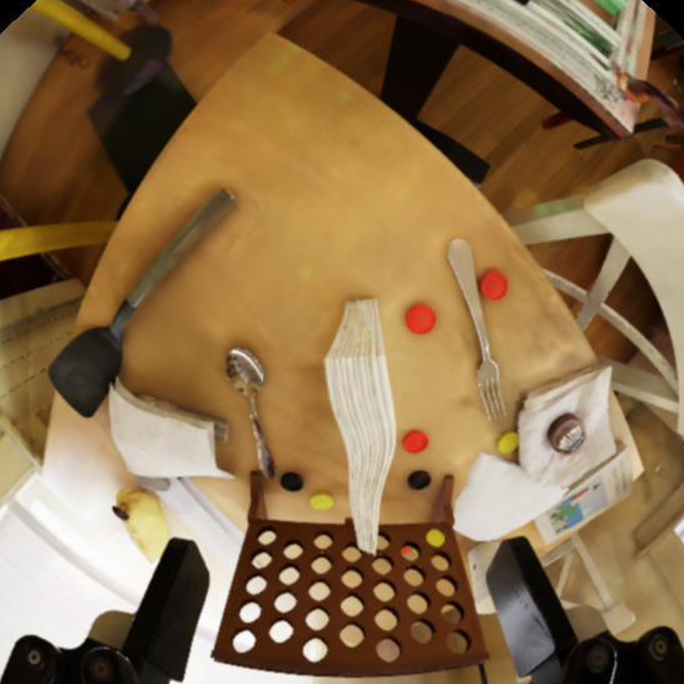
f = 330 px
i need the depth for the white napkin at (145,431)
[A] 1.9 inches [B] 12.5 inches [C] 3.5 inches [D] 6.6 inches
[B]

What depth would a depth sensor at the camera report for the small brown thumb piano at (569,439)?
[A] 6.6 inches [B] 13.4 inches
[B]

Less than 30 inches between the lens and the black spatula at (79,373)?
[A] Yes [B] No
[A]

